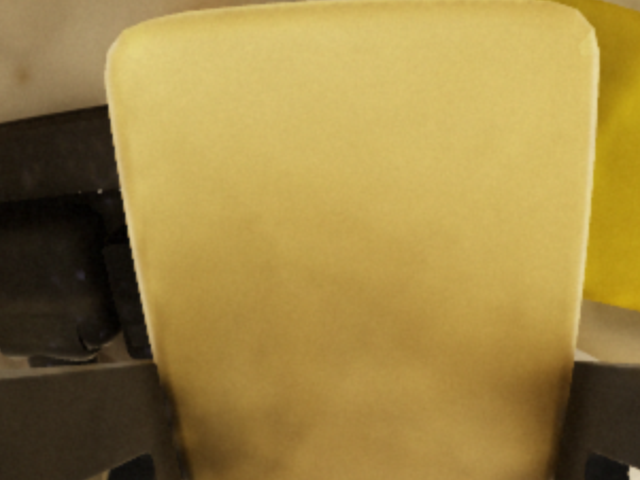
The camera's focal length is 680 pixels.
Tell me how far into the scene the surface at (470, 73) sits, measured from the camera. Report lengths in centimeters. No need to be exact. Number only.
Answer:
6
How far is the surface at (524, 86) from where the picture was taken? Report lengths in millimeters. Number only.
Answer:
60
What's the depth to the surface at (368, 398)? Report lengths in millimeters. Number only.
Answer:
73
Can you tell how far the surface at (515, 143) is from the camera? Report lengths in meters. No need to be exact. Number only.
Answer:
0.06
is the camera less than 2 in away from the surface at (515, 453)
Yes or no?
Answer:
no
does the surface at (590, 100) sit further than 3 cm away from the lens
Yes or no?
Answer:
yes
